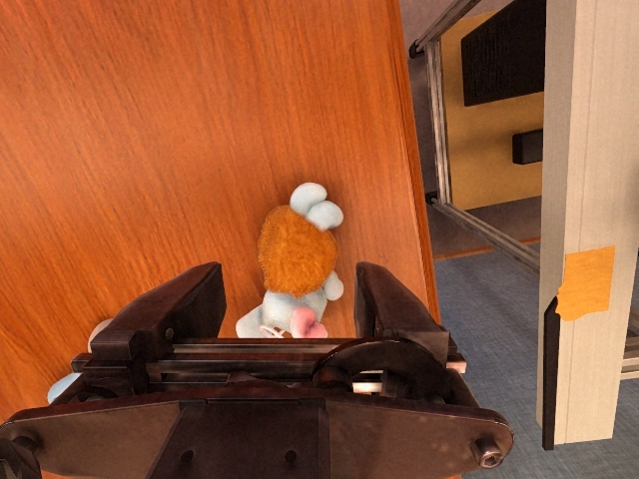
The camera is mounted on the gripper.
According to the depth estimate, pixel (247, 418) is 0.053 meters from the camera.
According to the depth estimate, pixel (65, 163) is 0.167 meters from the camera.
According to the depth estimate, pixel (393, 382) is 0.071 meters from the camera.
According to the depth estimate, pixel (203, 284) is 0.098 meters from the camera.
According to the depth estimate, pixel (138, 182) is 0.170 meters from the camera.
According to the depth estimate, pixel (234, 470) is 0.044 meters from the camera.
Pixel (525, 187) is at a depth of 0.633 meters.
